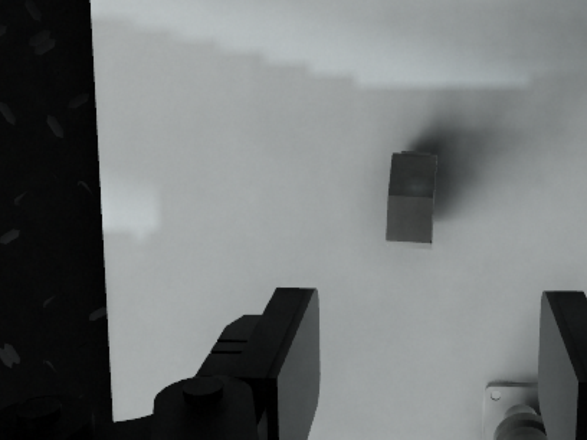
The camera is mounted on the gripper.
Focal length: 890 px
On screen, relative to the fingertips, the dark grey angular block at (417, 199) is higher.
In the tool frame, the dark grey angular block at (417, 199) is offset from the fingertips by 0.3 centimetres to the left, 1.8 centimetres up and 3.5 centimetres forward.
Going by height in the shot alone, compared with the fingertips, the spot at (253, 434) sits lower.
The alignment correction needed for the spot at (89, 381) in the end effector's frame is 8.7 centimetres to the left and 3.9 centimetres down.
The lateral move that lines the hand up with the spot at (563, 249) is 3.1 centimetres to the right.
